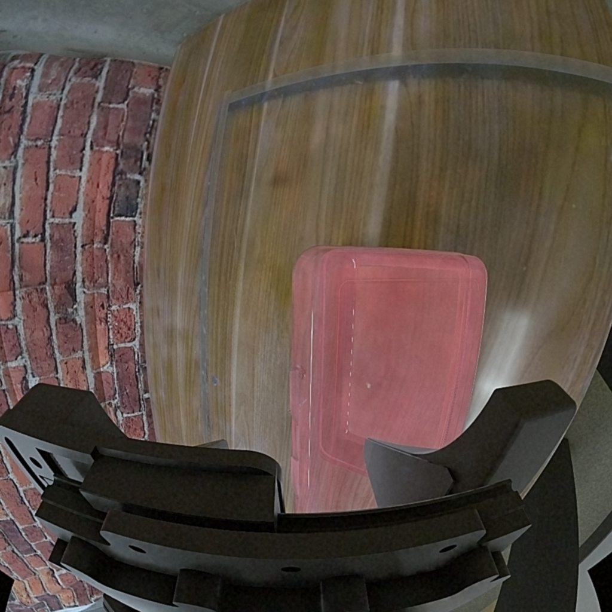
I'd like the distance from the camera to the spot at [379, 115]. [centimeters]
Roughly 23.8 centimeters
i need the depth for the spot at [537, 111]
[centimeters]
Roughly 15.2 centimeters
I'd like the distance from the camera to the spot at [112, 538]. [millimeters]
Roughly 25 millimeters
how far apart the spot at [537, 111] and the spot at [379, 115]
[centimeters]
Roughly 14.4 centimeters
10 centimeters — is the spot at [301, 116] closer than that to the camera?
No
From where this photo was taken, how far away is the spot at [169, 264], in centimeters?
Roughly 50.7 centimeters
